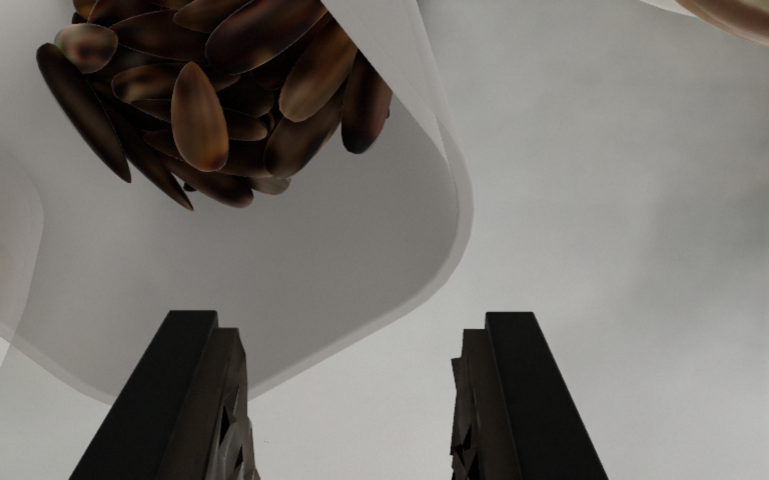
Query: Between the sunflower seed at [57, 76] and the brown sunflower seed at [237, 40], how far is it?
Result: Roughly 3.3cm
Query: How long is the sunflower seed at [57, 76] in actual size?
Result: Roughly 2.5cm
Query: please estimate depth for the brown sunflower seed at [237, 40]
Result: Roughly 12.3cm
